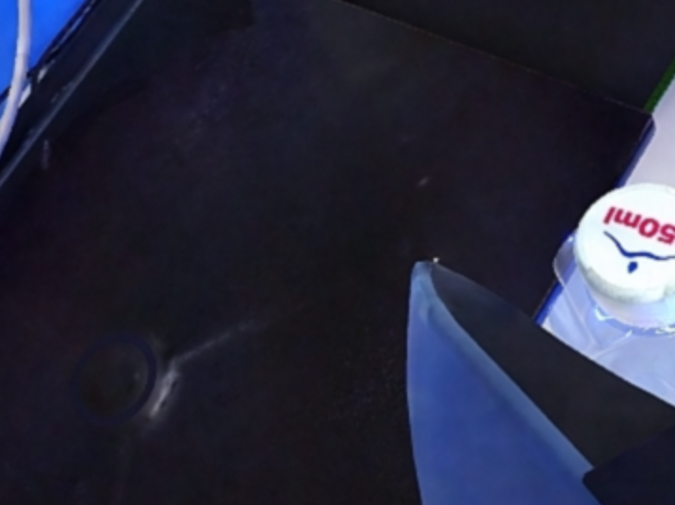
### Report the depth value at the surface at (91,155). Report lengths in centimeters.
45.6

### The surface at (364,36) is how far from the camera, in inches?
17.2

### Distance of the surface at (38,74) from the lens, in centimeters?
52.5

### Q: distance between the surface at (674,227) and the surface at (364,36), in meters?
0.206

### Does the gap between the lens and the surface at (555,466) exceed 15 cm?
no

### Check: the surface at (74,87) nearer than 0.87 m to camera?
yes

